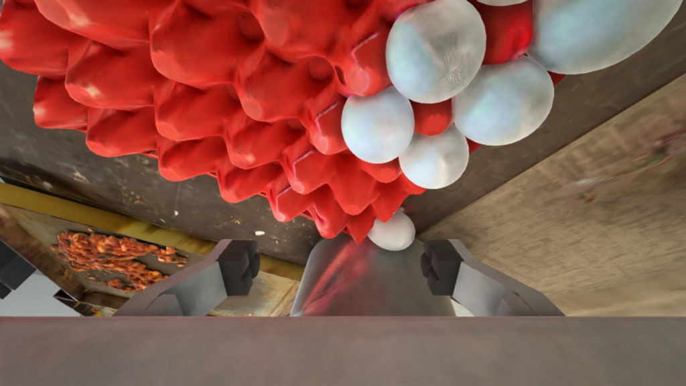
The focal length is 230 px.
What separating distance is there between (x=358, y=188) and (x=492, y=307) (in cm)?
12.4

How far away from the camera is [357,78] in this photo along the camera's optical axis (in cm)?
11.6

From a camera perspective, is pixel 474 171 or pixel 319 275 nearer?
pixel 474 171

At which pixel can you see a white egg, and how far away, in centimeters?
(444, 62), 9.3 centimeters

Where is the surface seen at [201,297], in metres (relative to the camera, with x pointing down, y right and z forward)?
(0.038, -0.052, 0.084)

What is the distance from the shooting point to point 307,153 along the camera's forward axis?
0.176 meters

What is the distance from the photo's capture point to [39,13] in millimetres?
130

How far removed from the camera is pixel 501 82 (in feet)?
0.339

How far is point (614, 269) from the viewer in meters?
0.326

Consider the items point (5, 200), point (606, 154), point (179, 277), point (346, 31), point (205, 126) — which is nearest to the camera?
point (179, 277)

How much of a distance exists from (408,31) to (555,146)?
174 millimetres

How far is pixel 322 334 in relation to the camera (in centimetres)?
5.0

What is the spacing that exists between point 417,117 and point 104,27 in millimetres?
170

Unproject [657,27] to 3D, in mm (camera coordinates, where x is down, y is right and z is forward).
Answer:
(-58, 110, 79)

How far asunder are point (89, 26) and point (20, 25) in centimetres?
5.7

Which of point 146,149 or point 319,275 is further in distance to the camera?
point 319,275

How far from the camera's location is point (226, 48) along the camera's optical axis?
0.134m

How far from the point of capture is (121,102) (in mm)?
146
